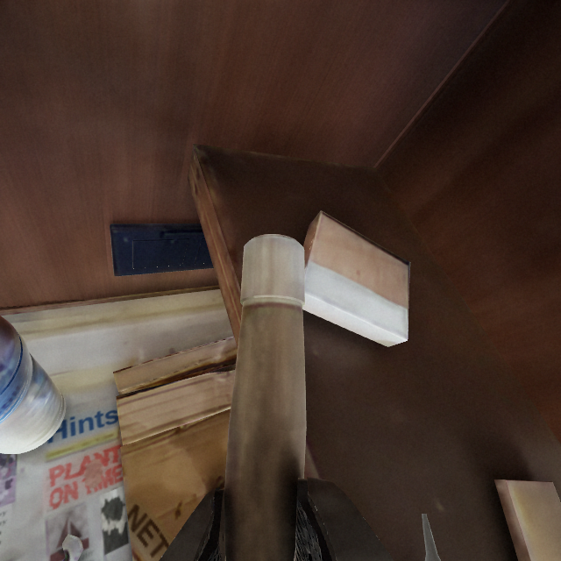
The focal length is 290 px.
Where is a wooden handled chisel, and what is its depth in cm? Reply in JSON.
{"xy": [281, 407], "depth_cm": 8.7}
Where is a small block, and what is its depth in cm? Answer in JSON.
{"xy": [372, 280], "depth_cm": 17.2}
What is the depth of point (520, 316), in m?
0.218
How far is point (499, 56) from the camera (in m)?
0.212
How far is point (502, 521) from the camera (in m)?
0.156
